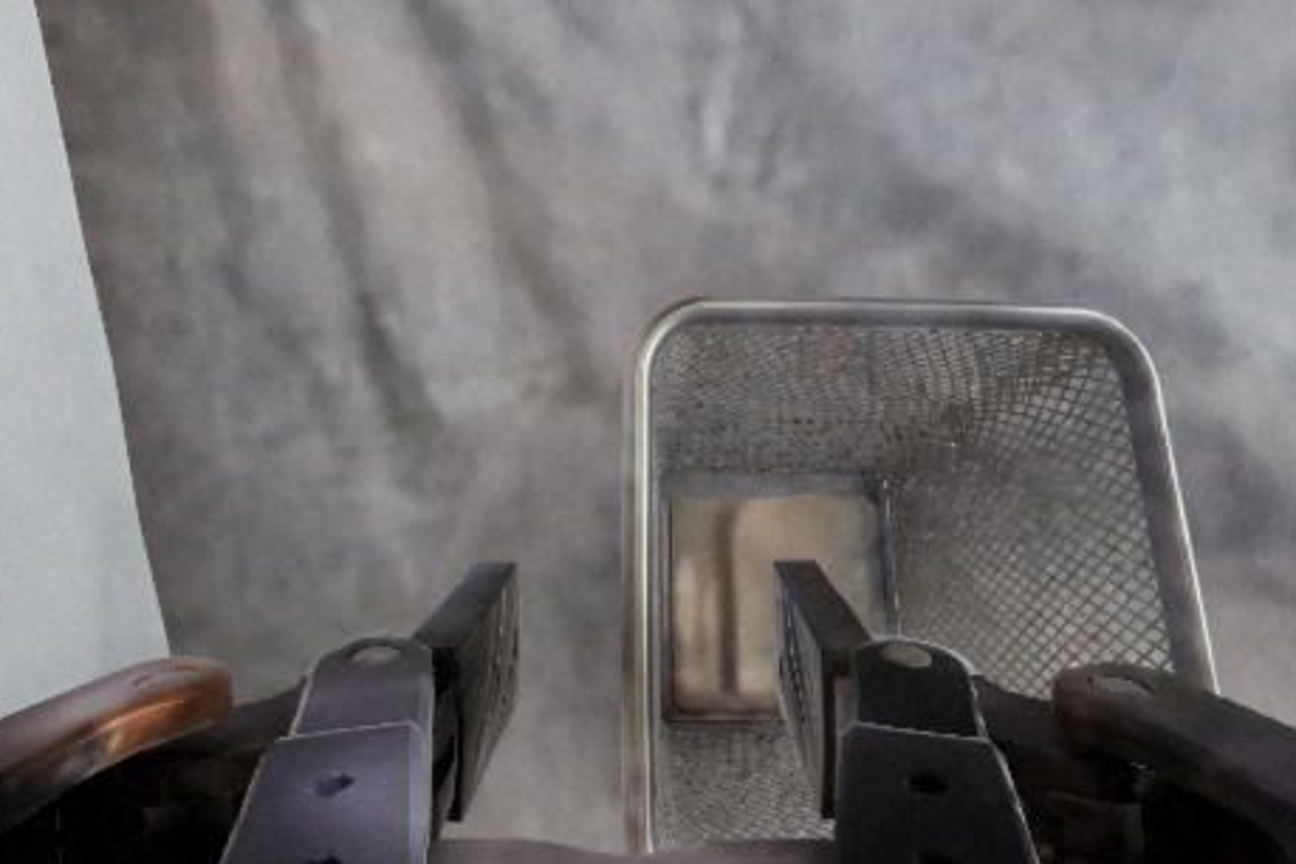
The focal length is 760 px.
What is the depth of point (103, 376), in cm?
18.9
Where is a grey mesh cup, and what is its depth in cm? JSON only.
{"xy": [687, 571], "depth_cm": 22.0}
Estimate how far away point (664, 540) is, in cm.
22.2
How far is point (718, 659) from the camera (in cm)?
21.4
